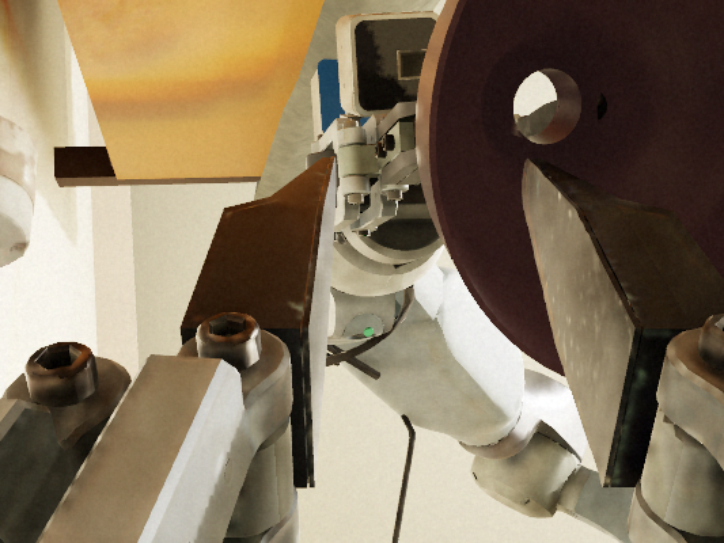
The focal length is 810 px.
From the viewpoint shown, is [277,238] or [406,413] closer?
[277,238]

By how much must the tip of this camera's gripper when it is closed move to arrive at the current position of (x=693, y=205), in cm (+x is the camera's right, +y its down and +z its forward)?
(7.5, -0.1, 7.7)

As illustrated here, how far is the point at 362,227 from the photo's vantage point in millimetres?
311

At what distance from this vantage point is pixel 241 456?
2.48 inches

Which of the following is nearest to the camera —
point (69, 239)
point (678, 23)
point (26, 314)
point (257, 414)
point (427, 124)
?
point (257, 414)

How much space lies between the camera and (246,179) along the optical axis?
163.1 centimetres

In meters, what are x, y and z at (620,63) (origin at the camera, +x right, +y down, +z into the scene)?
(0.069, -0.056, 0.214)

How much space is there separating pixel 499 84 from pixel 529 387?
510 mm

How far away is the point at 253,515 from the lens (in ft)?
0.237

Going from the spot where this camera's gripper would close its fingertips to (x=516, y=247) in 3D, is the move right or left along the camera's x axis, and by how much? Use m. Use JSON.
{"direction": "right", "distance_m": 0.028}

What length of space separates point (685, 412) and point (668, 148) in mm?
161

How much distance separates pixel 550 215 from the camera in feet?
0.366

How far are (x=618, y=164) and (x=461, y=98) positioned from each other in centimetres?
5.1

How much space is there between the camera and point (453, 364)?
1.799 ft

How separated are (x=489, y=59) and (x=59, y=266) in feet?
4.704

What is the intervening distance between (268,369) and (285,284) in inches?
0.64

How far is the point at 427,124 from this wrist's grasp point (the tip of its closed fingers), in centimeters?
1.6

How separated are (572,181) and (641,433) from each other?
4.3cm

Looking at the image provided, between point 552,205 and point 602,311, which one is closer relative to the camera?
point 602,311

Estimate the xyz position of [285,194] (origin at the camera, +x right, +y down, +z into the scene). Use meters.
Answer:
(-0.010, -0.010, 0.105)

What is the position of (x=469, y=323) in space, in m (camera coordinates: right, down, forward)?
(0.075, 0.036, 0.562)

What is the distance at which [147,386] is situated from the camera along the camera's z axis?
55 mm

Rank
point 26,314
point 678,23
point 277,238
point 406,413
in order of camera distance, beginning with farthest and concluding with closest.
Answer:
point 26,314 > point 406,413 > point 678,23 > point 277,238

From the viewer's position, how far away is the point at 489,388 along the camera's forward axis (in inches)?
23.01

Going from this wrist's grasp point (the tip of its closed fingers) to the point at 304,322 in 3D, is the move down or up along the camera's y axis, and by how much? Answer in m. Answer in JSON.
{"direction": "down", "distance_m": 0.021}

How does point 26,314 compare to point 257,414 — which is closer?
point 257,414

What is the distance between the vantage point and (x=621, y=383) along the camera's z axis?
80mm
